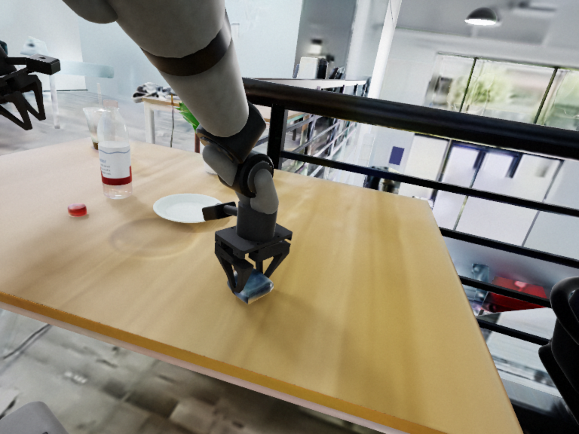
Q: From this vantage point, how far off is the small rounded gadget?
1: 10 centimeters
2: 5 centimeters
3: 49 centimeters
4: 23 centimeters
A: 3
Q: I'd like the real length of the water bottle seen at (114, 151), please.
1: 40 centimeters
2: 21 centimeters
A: 2
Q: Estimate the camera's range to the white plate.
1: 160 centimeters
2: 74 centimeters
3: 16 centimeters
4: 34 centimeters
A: 2
